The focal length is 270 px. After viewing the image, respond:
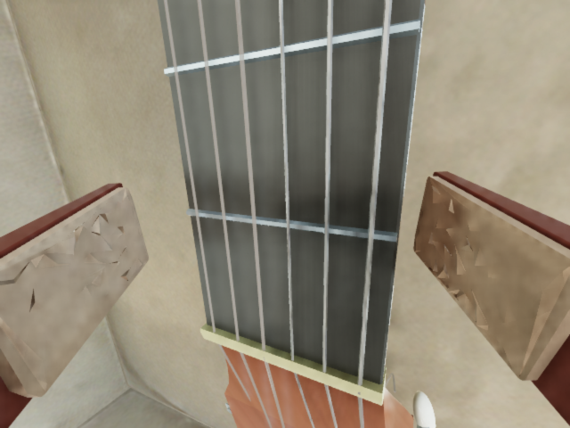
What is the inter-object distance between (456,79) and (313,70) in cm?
12.0

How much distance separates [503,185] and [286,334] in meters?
0.14

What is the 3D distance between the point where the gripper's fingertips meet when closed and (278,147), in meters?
0.02

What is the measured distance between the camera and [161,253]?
25.8 cm

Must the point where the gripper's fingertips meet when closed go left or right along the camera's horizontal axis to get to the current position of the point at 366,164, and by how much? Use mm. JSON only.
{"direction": "right", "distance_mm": 17}

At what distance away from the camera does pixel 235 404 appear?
11.4 cm

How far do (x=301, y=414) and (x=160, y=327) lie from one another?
0.838ft

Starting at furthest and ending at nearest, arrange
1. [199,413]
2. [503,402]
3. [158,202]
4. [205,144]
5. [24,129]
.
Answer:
[199,413], [24,129], [158,202], [503,402], [205,144]

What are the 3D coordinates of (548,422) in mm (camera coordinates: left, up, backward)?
(-162, -128, -164)

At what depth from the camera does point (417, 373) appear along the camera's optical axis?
0.19 metres

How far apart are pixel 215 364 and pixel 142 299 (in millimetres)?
106

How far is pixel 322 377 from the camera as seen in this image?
0.215 ft

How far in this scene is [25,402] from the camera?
4.2 cm

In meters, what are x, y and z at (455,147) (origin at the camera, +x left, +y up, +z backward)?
(-0.089, 0.035, -0.139)

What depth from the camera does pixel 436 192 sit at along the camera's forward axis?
0.06 meters

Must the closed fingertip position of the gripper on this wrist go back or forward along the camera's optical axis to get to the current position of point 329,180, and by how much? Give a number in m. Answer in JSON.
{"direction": "back", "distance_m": 0.020}

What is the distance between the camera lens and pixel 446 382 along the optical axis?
0.18 m

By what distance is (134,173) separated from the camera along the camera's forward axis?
24.0cm

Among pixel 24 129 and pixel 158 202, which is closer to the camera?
pixel 158 202

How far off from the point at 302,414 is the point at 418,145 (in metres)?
0.14

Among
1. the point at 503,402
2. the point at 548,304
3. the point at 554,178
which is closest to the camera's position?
the point at 548,304

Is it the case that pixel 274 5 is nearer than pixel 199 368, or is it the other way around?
pixel 274 5

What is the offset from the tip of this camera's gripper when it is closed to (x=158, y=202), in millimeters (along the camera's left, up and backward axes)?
(111, 12, -165)

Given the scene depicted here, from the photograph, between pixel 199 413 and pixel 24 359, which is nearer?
pixel 24 359

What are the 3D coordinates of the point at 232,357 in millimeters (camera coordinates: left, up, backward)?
(18, -50, -94)

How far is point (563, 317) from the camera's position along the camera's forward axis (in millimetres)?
36

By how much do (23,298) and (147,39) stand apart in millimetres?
214
